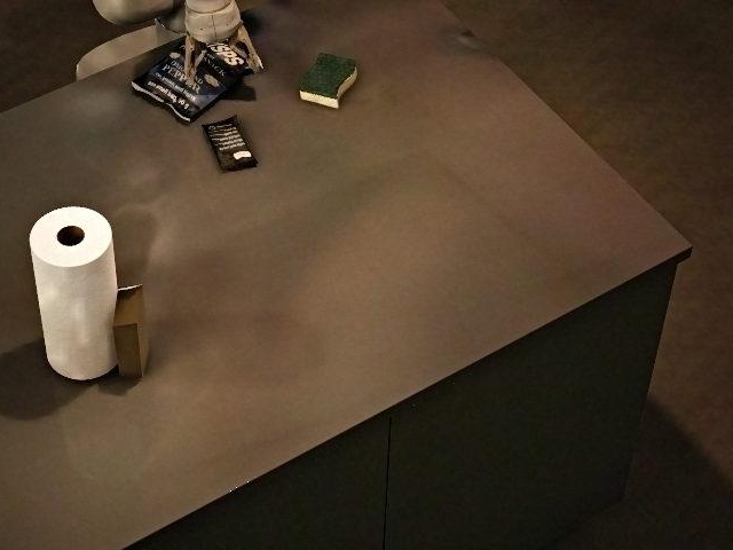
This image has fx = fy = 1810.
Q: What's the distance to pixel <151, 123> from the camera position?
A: 3.23 m
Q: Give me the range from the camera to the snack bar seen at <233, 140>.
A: 3.19 m
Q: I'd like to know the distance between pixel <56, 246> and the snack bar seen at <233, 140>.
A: 0.60 m
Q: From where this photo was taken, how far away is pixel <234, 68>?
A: 3.29 m
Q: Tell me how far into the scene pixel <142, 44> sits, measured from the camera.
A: 4.21 m
